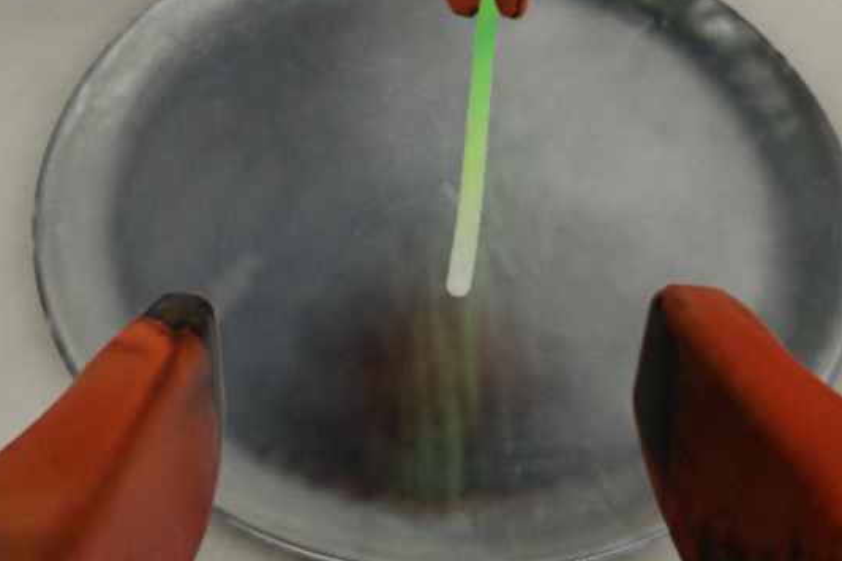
**The long thin green stalk left of the gripper? Format: JSON**
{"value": false}

**I need to line up with the spot at pixel (705, 269). How far sideways (inches)? No need to be exact. Format: JSON Use signs: + is left.**
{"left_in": -4}

**Tell me the sideways distance I'd have to cover to line up with the spot at pixel (550, 131). Give it in inches. No need to be exact. Format: JSON Use signs: + is left.**
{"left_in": -2}

**12 inches forward along the gripper axis — would that still leave it short of the long thin green stalk? Format: JSON**
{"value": false}

